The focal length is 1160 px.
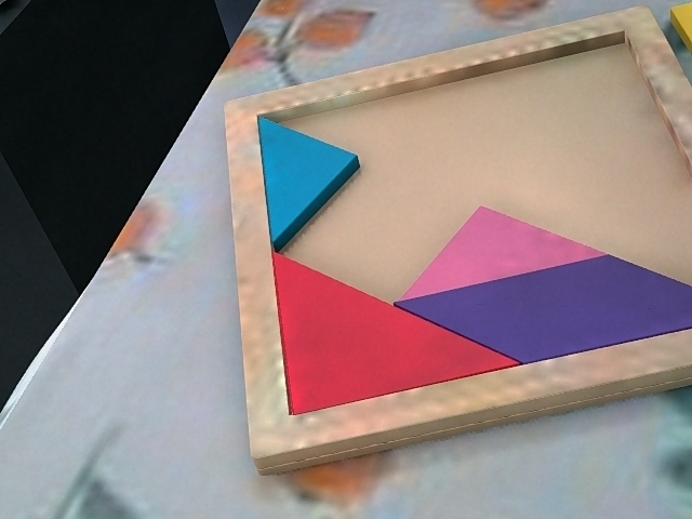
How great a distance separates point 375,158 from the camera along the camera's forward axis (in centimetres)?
30.1

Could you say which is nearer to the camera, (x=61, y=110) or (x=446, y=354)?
(x=446, y=354)

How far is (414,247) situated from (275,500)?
0.235 feet

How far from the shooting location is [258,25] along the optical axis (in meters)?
0.357

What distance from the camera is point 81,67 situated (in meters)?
0.429

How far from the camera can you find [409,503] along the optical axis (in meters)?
0.234

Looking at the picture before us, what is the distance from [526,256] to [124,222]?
0.813 ft

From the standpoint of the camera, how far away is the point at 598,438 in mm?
236

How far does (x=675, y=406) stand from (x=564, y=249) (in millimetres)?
44

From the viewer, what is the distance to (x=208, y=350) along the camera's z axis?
0.272 meters

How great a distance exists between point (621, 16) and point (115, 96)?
215 mm

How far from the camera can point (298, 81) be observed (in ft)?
1.096

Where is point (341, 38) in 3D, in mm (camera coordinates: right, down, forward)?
(-1, -66, 344)

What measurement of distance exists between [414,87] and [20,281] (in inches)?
8.60

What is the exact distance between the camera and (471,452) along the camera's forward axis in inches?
9.42

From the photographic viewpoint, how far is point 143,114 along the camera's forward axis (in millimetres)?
471

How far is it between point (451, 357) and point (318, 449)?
0.113 feet

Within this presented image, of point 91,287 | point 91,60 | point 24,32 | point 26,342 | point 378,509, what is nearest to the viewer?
point 378,509

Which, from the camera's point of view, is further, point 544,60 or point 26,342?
point 26,342

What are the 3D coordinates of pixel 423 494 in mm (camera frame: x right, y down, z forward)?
(16, 48, 235)

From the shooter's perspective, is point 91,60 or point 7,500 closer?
point 7,500

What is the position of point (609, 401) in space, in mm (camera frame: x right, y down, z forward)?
(55, 30, 240)

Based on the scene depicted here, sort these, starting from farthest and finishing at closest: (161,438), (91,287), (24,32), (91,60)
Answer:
(91,60), (24,32), (91,287), (161,438)
